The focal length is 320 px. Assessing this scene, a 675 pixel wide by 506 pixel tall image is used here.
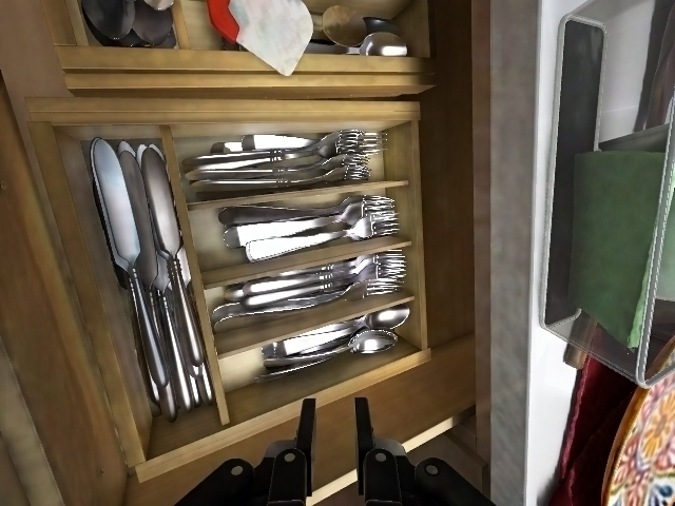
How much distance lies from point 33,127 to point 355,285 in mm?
289

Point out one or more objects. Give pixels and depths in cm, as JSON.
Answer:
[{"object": "fork", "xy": [245, 233], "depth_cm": 32.0}, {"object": "spoon", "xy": [289, 361], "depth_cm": 34.9}, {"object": "silver cutlery handle", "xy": [152, 175], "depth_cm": 26.5}, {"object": "wooden cutlery tray", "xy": [186, 134], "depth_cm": 27.9}]

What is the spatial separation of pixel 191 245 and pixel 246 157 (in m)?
0.101

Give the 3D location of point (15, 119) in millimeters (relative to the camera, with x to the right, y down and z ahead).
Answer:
(-254, -105, 254)

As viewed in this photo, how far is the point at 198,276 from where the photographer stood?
0.265 meters

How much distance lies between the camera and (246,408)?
31.5 cm

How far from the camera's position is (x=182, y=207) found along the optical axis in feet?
0.825

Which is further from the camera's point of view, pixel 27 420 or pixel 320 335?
pixel 320 335

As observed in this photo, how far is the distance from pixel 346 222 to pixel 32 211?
0.898ft

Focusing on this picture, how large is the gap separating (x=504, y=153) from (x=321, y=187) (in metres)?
0.189

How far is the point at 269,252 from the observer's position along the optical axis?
32.4 centimetres

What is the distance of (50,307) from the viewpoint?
24.2 cm

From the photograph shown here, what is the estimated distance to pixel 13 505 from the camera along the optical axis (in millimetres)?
179

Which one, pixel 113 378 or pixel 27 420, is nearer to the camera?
pixel 27 420

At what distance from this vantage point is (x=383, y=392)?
1.333 ft

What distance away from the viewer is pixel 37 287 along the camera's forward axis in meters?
0.229

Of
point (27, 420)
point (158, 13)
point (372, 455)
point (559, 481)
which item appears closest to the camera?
point (372, 455)

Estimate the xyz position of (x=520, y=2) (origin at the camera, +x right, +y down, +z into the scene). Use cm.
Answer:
(11.4, -15.6, 20.0)
